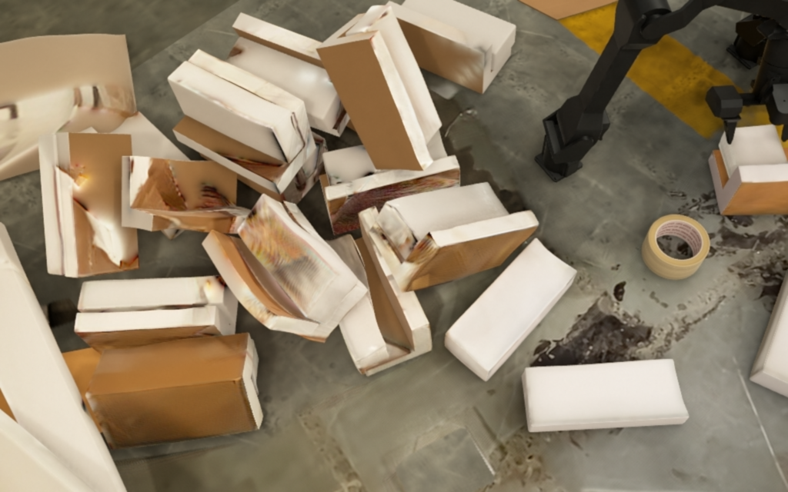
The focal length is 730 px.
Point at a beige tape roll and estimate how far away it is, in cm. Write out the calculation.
Pixel: (662, 267)
Edges: (660, 276), (690, 218)
Apparent span = √((690 - 660)² + (276 - 218)²) = 65 px
Real span ≈ 10.9 cm
Depth = focal length · real span / apparent span = 730 · 10.9 / 65 = 122.4 cm
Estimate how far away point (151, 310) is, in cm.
114.4
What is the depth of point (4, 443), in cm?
101.8
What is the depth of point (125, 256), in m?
1.233
